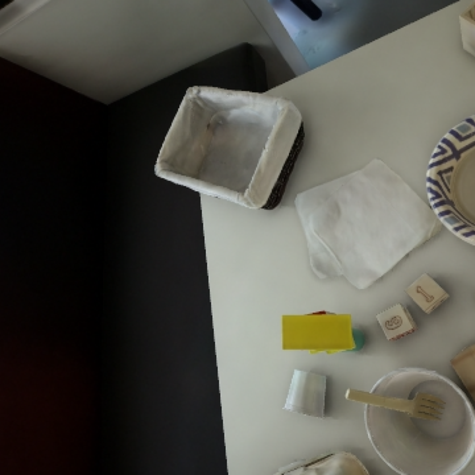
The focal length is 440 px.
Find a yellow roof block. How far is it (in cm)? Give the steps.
Location: (297, 327)
Opposite edges: (281, 331), (351, 331)
Size in the image = 351 - 281 = 70 px
Physical size ≈ 6.0 cm
Distance = focal length · physical size / size in the image = 440 · 6.0 / 70 = 37.7 cm
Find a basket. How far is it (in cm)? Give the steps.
Location: (203, 149)
Opposite edges: (174, 119), (294, 163)
Size in the image = √((294 - 174)² + (163 - 119)²) = 128 px
Physical size ≈ 18.6 cm
Distance = focal length · physical size / size in the image = 440 · 18.6 / 128 = 63.9 cm
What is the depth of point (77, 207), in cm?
109.8
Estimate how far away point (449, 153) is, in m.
0.47
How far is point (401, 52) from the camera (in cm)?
56.8
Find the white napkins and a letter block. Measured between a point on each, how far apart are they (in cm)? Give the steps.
White napkins: at (366, 234), depth ≈ 53.4 cm
Letter block: at (426, 290), depth ≈ 45.9 cm
Offset in the image plane ≈ 7.4 cm
Depth offset = 53.4 - 45.9 = 7.5 cm
Straight-line distance = √(offset in the image plane² + depth offset²) = √(7.4² + 7.5²) = 10.5 cm
